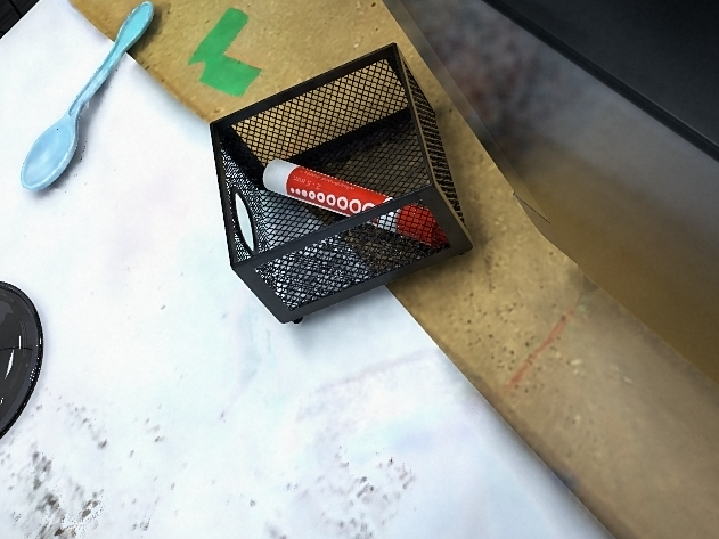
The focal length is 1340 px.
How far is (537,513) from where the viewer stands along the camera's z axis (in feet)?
1.980

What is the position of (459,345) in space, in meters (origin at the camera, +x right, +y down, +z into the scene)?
(0.050, 0.038, 0.665)

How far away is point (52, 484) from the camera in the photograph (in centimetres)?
73.8

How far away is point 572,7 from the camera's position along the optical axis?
351 millimetres

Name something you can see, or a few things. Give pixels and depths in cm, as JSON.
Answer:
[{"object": "black mesh basket", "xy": [423, 109], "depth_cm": 70.3}]

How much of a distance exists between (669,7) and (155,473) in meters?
0.452

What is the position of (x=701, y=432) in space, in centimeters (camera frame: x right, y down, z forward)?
(15.1, 7.2, 58.9)

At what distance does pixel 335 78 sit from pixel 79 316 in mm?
215

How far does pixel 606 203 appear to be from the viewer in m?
0.451

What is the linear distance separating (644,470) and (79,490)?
1.019ft

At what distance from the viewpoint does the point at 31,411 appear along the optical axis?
770 mm

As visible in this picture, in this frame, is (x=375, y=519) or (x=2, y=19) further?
(x=2, y=19)

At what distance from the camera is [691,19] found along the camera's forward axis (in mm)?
332

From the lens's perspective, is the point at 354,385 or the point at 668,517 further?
the point at 354,385

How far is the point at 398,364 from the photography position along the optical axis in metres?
0.673

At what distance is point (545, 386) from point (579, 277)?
58mm

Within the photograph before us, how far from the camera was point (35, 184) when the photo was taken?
2.773ft

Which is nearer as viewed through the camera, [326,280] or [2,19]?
[326,280]
